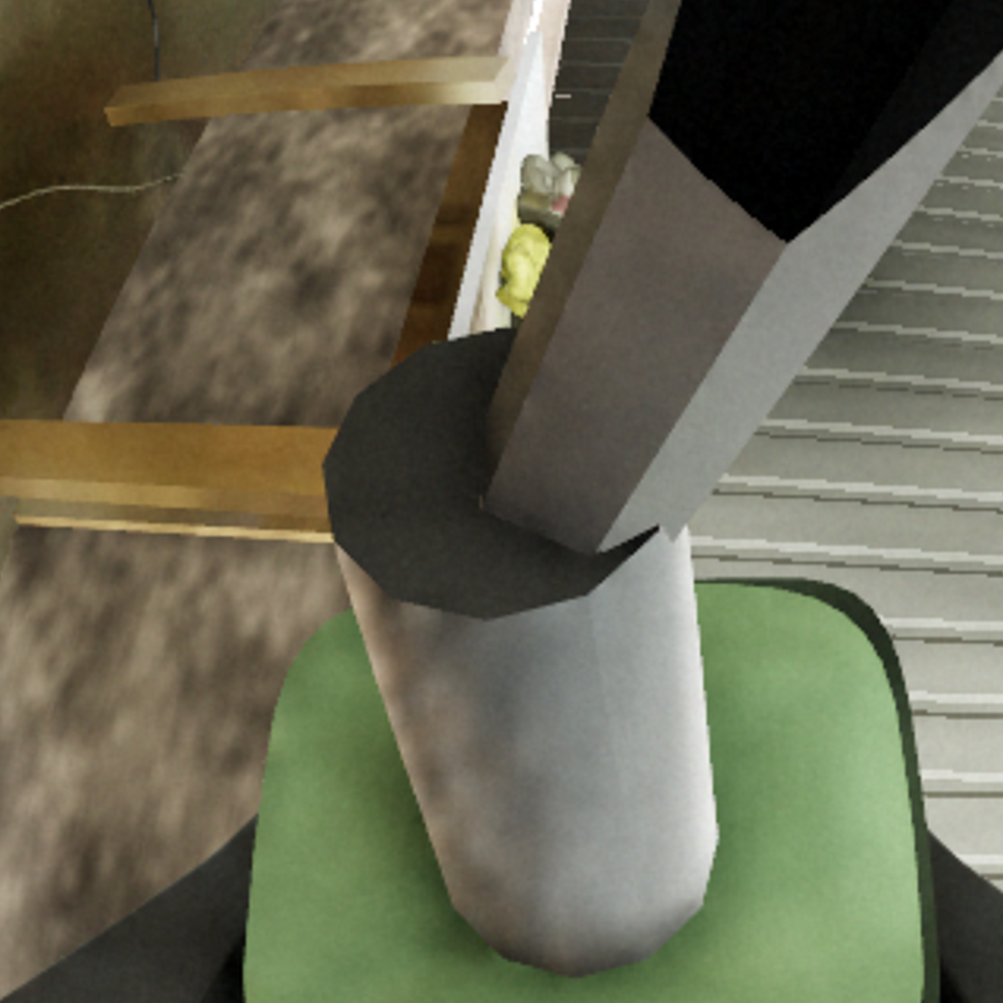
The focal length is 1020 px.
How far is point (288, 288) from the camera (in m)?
1.671
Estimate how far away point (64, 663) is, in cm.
131.6
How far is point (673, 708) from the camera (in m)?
0.035
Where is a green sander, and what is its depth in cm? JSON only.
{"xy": [604, 925], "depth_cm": 5.0}
